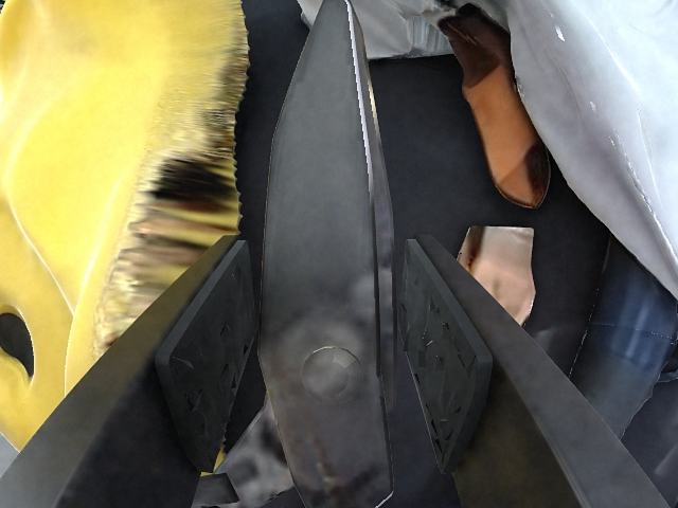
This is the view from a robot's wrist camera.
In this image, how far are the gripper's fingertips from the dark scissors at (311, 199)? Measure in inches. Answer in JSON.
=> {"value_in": 0.8}
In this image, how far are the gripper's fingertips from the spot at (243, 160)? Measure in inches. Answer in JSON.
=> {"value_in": 9.8}
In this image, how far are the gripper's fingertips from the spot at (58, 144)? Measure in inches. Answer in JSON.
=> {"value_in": 11.2}
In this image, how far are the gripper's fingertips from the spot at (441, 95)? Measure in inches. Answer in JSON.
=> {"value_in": 10.5}
